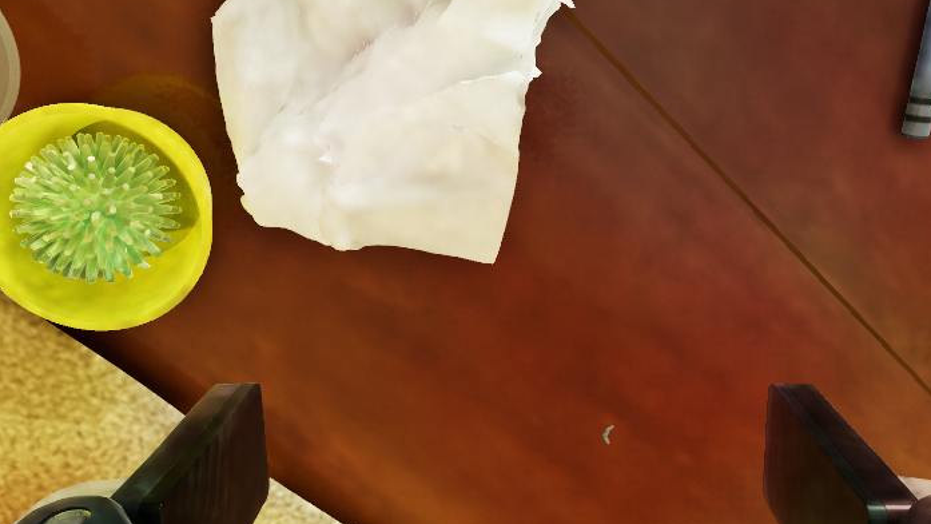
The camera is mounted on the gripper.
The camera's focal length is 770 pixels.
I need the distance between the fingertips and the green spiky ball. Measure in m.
0.118m
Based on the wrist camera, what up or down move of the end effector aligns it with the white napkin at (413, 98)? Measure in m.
up 0.054m
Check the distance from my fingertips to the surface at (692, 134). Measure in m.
0.126m
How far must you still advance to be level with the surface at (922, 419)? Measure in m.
0.130m
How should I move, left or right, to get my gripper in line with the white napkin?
left
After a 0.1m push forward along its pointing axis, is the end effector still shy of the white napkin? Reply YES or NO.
NO
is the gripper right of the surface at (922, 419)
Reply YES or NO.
NO
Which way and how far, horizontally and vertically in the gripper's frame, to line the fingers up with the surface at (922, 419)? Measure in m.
right 0.152m and down 0.068m
